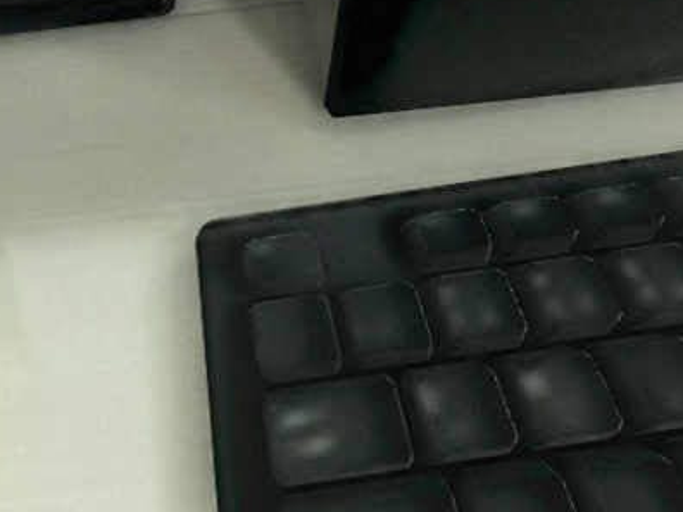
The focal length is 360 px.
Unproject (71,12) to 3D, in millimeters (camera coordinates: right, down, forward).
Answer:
(-107, -94, 128)

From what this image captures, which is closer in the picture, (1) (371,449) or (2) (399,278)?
(1) (371,449)

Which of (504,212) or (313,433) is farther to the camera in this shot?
(504,212)

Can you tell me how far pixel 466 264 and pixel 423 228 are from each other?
1.3 cm

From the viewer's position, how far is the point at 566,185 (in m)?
0.106

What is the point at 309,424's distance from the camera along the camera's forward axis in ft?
0.209

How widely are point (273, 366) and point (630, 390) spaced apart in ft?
0.220

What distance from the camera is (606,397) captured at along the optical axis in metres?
0.077

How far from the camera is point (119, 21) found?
0.451 ft

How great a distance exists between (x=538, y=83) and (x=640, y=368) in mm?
96

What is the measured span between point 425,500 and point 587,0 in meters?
0.127

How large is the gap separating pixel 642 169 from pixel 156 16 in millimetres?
169

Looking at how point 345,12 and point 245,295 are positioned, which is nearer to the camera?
point 245,295

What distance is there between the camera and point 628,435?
80mm

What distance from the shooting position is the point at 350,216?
0.093 m

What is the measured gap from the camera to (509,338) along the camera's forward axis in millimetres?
80

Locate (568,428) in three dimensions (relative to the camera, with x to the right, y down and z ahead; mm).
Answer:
(38, 32, 73)

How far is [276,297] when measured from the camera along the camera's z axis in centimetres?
8.0

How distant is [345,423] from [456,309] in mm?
33

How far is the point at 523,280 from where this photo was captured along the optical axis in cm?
8.7

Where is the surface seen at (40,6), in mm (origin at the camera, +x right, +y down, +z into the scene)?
(-116, -95, 123)
